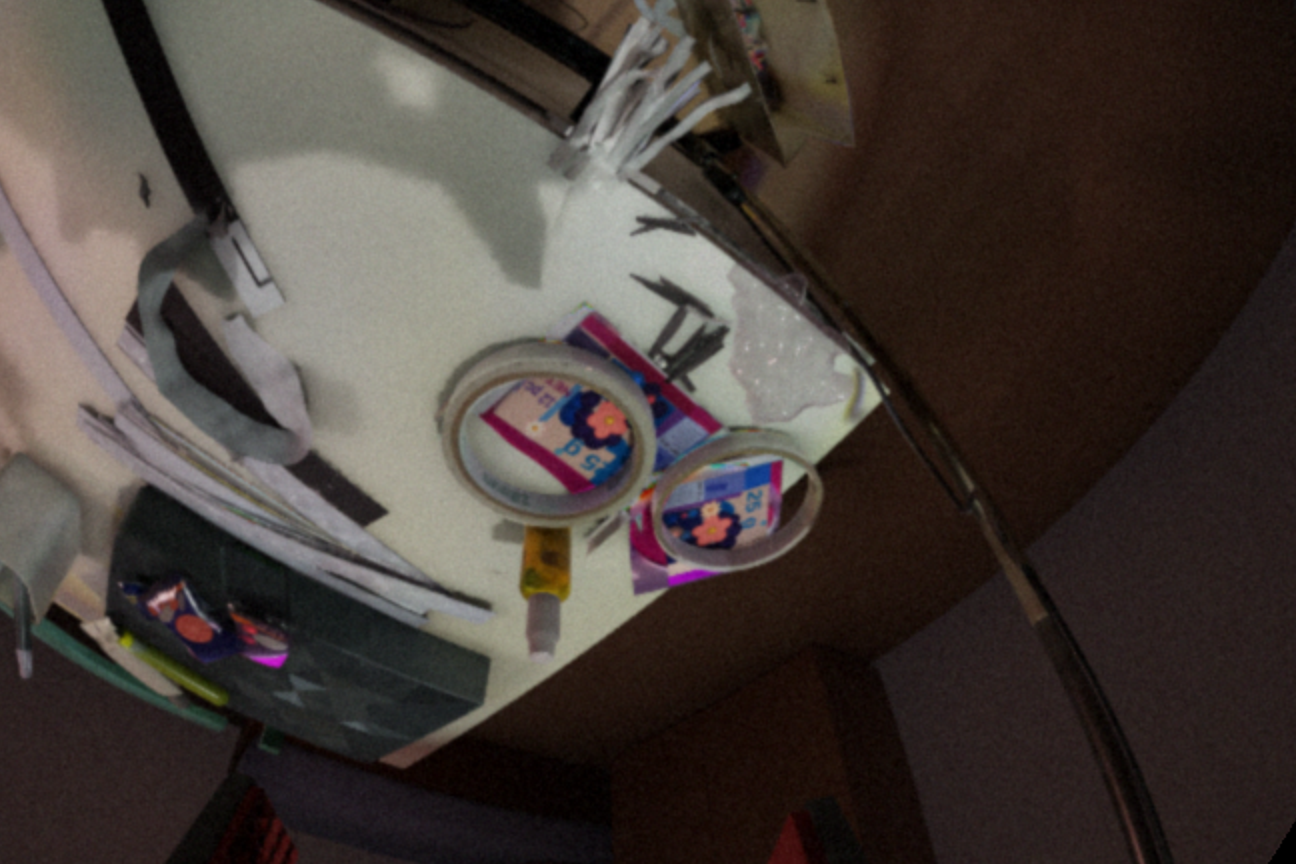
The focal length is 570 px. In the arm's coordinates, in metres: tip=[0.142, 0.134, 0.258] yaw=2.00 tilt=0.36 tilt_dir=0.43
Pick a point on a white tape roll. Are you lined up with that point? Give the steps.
White tape roll: at (681, 473)
Where the gripper would land: (555, 333)
Gap right in the picture ≈ 0.056 m
Gap up in the picture ≈ -0.063 m
Picture right, in the arm's axes = (cos(yaw), sin(yaw)) = (cos(2.00), sin(2.00)) = (-0.416, 0.909)
Picture up, in the arm's axes = (-sin(yaw), cos(yaw)) = (-0.909, -0.416)
Move = gap right × picture right + gap up × picture up = 0.056 × (-0.416, 0.909) + (-0.063) × (-0.909, -0.416) = (0.034, 0.077) m
Goal = tip + move = (0.142, 0.134) + (0.034, 0.077) = (0.176, 0.211) m
Length of the move = √(0.034² + 0.077²) = 0.084 m
Lined up (within 0.02 m)? 0.084 ≥ 0.02, so no
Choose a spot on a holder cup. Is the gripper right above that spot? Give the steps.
Holder cup: at (39, 519)
Where the gripper would land: (555, 333)
Gap right in the picture ≈ -0.353 m
Gap up in the picture ≈ -0.107 m
Picture right, in the arm's axes = (cos(yaw), sin(yaw)) = (cos(2.00), sin(2.00)) = (-0.416, 0.909)
Picture up, in the arm's axes = (-sin(yaw), cos(yaw)) = (-0.909, -0.416)
Move = gap right × picture right + gap up × picture up = -0.353 × (-0.416, 0.909) + (-0.107) × (-0.909, -0.416) = (0.244, -0.276) m
Goal = tip + move = (0.142, 0.134) + (0.244, -0.276) = (0.386, -0.142) m
Length of the move = √(0.244² + (-0.276)²) = 0.368 m
Lined up (within 0.02 m)? 0.368 ≥ 0.02, so no
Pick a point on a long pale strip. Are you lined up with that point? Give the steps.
Long pale strip: at (83, 337)
Where the gripper would land: (555, 333)
Gap right in the picture ≈ -0.254 m
Gap up in the picture ≈ 0.007 m
Picture right, in the arm's axes = (cos(yaw), sin(yaw)) = (cos(2.00), sin(2.00)) = (-0.416, 0.909)
Picture up, in the arm's axes = (-sin(yaw), cos(yaw)) = (-0.909, -0.416)
Move = gap right × picture right + gap up × picture up = -0.254 × (-0.416, 0.909) + 0.007 × (-0.909, -0.416) = (0.099, -0.234) m
Goal = tip + move = (0.142, 0.134) + (0.099, -0.234) = (0.241, -0.100) m
Length of the move = √(0.099² + (-0.234)²) = 0.254 m
Lined up (within 0.02 m)? 0.254 ≥ 0.02, so no
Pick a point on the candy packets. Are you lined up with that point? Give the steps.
Candy packets: at (211, 647)
Where the gripper would land: (555, 333)
Gap right in the picture ≈ -0.218 m
Gap up in the picture ≈ -0.180 m
Picture right, in the arm's axes = (cos(yaw), sin(yaw)) = (cos(2.00), sin(2.00)) = (-0.416, 0.909)
Picture up, in the arm's axes = (-sin(yaw), cos(yaw)) = (-0.909, -0.416)
Move = gap right × picture right + gap up × picture up = -0.218 × (-0.416, 0.909) + (-0.180) × (-0.909, -0.416) = (0.254, -0.123) m
Goal = tip + move = (0.142, 0.134) + (0.254, -0.123) = (0.396, 0.011) m
Length of the move = √(0.254² + (-0.123)²) = 0.282 m
Lined up (within 0.02 m)? 0.282 ≥ 0.02, so no
